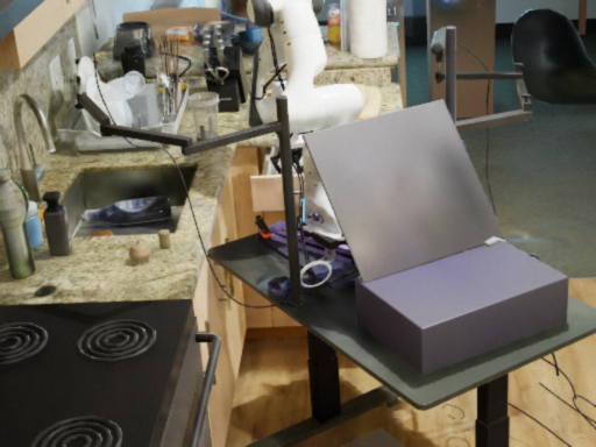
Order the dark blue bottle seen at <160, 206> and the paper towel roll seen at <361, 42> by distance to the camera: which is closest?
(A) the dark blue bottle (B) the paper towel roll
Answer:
A
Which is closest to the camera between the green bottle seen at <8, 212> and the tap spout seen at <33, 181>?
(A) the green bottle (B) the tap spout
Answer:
A
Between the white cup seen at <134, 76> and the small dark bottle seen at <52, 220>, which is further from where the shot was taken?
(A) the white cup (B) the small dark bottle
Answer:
A
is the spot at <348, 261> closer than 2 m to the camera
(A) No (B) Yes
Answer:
A
